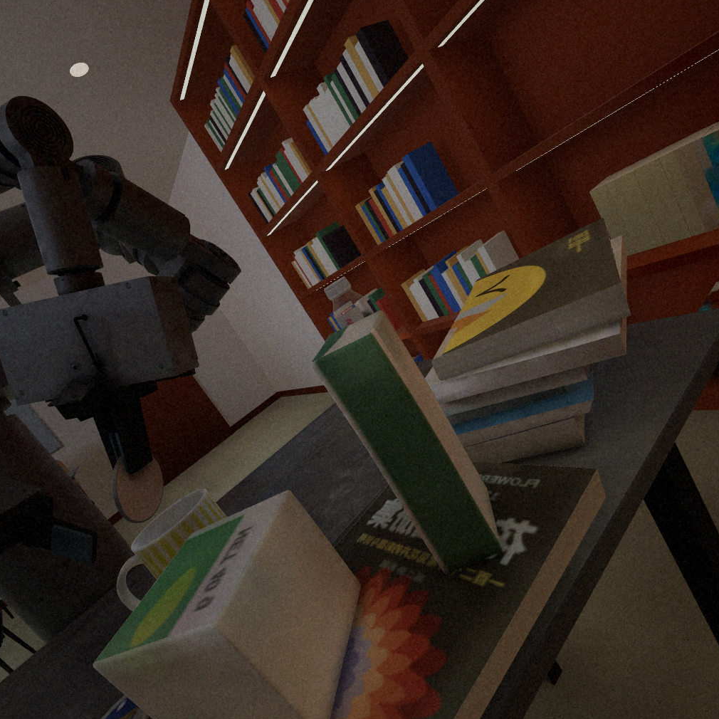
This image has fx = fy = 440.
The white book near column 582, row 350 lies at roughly 290 millimeters from the camera.
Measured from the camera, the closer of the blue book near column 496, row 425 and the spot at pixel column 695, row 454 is the blue book near column 496, row 425.
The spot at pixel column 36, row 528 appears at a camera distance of 395 millimeters.
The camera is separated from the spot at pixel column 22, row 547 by 595 millimeters.
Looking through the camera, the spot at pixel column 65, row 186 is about 354 millimeters away.
